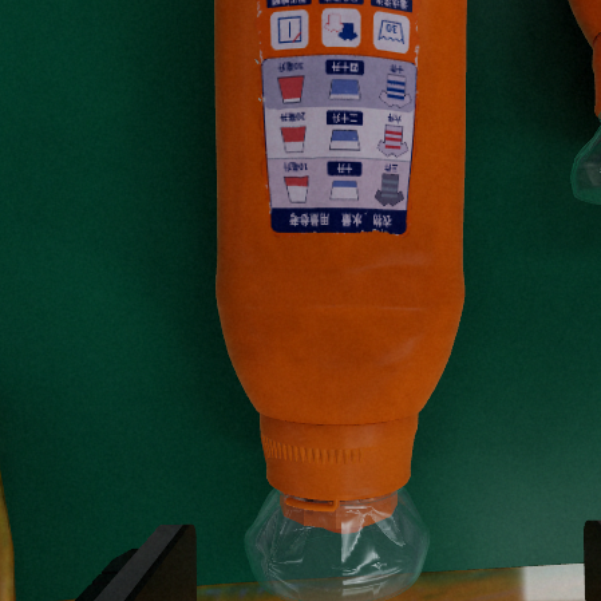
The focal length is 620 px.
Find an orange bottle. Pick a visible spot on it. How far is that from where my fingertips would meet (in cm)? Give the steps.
Where the fingertips would meet: at (388, 553), depth ≈ 14.3 cm
Orange bottle: at (362, 249), depth ≈ 19.3 cm
Forward = object depth - fingertip depth = 19.3 - 14.3 = 5.0 cm
Right of the fingertips ≈ -0.7 cm
Down from the fingertips ≈ -7.1 cm
Straight-line distance = √(forward² + right² + down²) = √(5.0² + (-0.7)² + (-7.1)²) = 8.7 cm
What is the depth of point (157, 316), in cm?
25.6
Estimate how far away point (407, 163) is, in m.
0.197
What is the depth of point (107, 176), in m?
0.257
